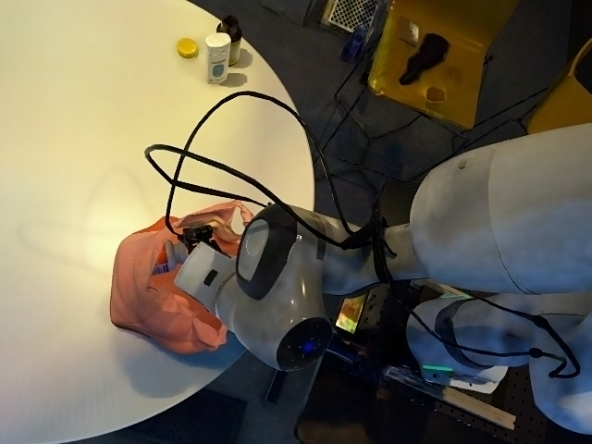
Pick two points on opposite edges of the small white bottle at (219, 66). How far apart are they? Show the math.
True span ≈ 4.7 cm
Edges: (205, 66), (228, 66)
Apparent span = 228 − 205 = 23 px
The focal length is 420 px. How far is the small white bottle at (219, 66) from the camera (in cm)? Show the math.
Distance = focal length × true span / apparent span = 420 × 4.7 / 23 = 85.8 cm
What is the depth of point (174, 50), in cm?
87.0
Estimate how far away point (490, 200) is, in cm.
26.1
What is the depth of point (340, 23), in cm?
229.2
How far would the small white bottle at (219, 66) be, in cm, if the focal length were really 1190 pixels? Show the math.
Distance = focal length × true span / apparent span = 1190 × 4.7 / 23 = 243.2 cm
